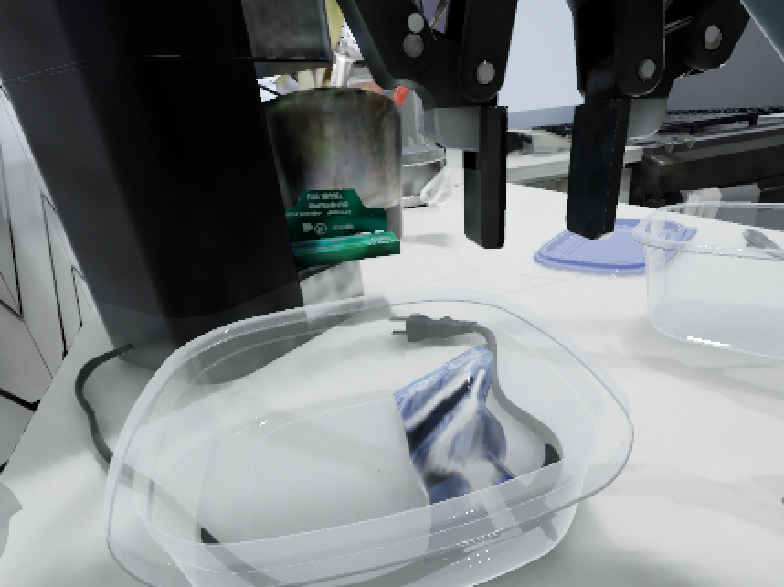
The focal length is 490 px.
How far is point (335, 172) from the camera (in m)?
0.48
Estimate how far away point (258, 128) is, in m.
0.28
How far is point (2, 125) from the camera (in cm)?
36.1
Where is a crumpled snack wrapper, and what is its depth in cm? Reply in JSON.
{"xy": [439, 447], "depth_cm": 20.2}
